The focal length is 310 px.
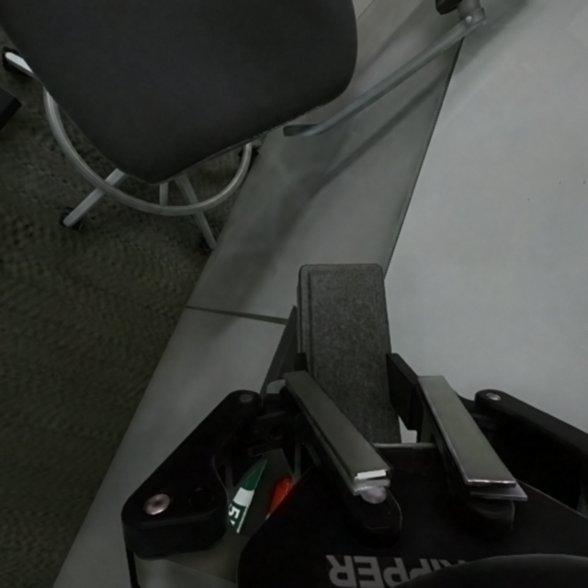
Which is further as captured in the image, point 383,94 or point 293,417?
point 383,94

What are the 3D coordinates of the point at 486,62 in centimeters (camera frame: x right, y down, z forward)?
(21.4, -25.6, 34.8)

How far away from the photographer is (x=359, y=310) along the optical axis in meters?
0.174

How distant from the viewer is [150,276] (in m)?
1.049

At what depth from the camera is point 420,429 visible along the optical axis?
127mm

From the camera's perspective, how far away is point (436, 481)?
0.081 meters

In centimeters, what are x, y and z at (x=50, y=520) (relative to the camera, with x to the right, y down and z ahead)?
(-70.9, 65.9, 91.3)

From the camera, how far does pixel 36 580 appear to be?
2.941 ft

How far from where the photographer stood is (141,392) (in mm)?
1034

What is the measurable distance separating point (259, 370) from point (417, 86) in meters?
0.473

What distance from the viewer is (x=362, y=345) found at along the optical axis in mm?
168

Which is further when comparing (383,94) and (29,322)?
(29,322)

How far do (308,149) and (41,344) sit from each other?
0.919 metres

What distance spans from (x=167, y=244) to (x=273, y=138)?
537 millimetres

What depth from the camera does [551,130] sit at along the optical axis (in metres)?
0.246

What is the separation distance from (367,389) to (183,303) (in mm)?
1033

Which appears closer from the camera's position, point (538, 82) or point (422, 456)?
point (422, 456)

